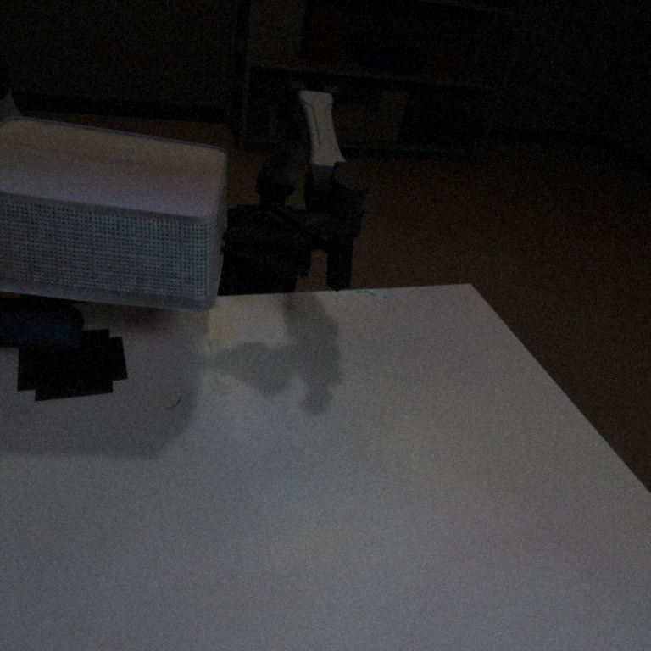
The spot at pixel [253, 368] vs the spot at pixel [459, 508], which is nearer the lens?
the spot at pixel [459, 508]
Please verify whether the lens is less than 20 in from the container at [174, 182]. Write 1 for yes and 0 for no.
0
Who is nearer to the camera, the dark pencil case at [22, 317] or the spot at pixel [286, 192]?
the dark pencil case at [22, 317]
